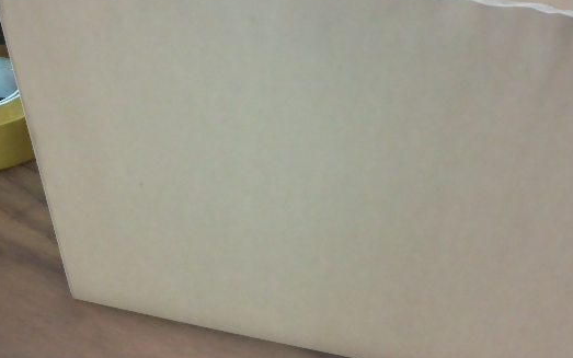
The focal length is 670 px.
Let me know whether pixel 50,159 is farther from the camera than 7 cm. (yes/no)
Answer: Yes.
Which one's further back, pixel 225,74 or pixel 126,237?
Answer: Pixel 126,237 is further.
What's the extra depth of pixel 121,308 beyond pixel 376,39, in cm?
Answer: Estimated 6.8 cm.
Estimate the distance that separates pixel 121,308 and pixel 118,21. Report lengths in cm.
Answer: I'd say 8.7 cm.
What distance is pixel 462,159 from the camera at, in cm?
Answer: It's roughly 12.3 cm from the lens.
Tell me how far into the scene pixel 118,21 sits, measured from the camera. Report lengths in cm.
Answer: The depth is 11.9 cm.
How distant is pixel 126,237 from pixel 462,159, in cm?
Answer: About 8.0 cm.
